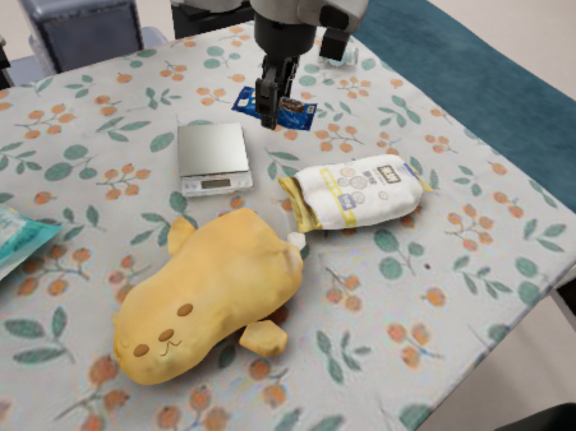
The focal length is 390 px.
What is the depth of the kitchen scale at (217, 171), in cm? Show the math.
Real span ≈ 9.8 cm
Edge pixels: (179, 161), (247, 155)
Apparent span = sqrt((247 - 179)^2 + (161 - 155)^2) = 68 px
Distance = focal length * real span / apparent span = 390 * 9.8 / 68 = 56.2 cm
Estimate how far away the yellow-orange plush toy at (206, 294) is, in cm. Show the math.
Real span ≈ 18.4 cm
Edge pixels: (121, 305), (299, 283)
Apparent span = sqrt((299 - 121)^2 + (305 - 283)^2) = 179 px
Distance = focal length * real span / apparent span = 390 * 18.4 / 179 = 40.1 cm
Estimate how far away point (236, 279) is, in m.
0.403
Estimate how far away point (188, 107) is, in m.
0.650
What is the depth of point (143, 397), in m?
0.389
